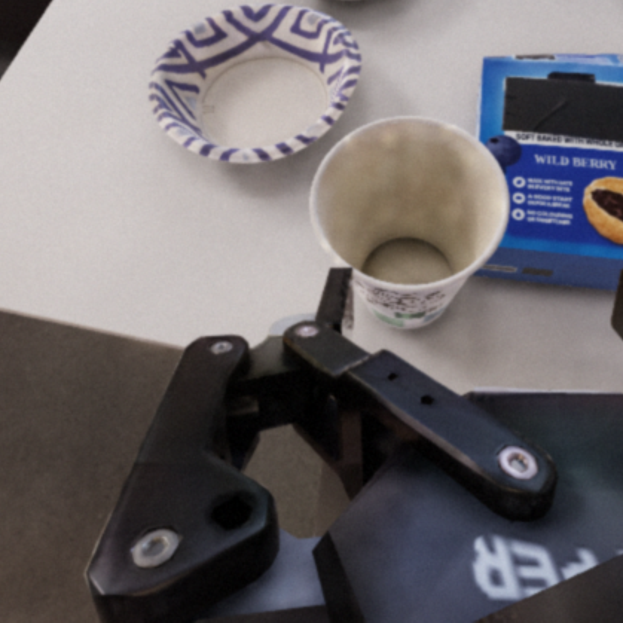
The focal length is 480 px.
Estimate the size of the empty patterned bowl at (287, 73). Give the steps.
Real size ≈ 14.9 cm
Edges: (148, 83), (356, 83)
Size in the image = 356 − 148 = 208 px
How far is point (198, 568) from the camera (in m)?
0.061
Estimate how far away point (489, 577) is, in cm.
6.1
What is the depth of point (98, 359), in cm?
108.5
